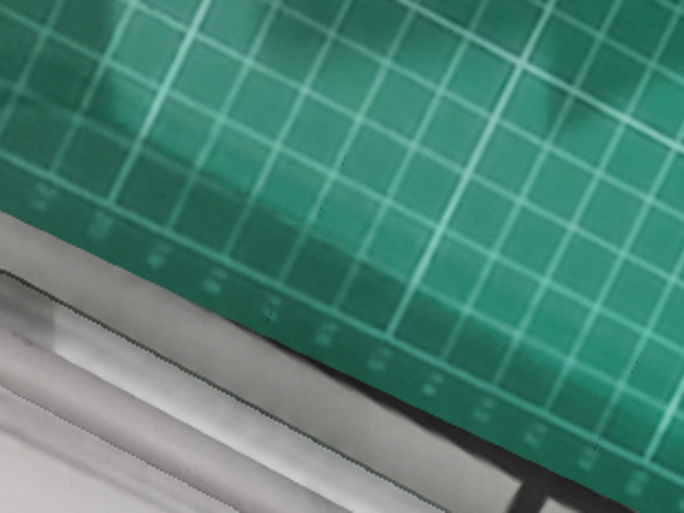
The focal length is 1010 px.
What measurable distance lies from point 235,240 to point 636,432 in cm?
7.6

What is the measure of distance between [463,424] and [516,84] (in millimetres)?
57

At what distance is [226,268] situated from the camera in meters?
0.165

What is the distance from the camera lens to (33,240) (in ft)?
0.535

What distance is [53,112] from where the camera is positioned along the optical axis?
6.34 inches

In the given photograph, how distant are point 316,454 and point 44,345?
0.038 meters

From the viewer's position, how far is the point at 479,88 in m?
0.170

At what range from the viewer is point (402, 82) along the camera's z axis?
0.552 ft

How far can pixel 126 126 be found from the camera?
6.40 inches

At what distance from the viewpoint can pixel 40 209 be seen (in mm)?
161

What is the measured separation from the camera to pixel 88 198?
0.162 metres

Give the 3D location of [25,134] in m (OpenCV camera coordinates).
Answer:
(-0.050, -0.019, 0.160)

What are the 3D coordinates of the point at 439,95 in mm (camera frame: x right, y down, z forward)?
(16, -26, 169)

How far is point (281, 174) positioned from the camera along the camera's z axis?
0.166 metres

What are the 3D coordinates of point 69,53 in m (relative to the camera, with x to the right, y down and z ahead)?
(-0.043, -0.032, 0.161)
